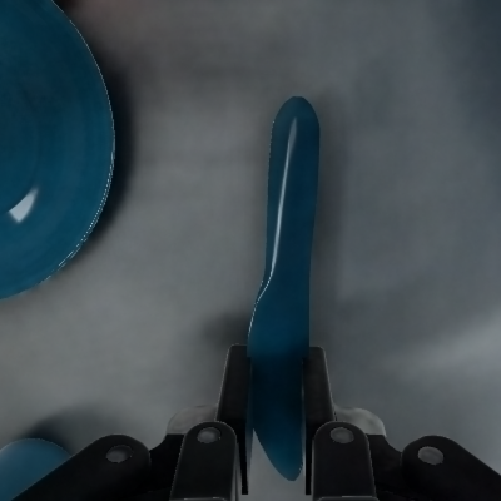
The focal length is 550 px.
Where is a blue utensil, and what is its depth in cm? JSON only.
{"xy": [287, 294], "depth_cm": 14.9}
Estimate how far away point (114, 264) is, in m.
0.172
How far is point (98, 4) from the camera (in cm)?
15.8
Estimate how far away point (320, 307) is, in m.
0.174
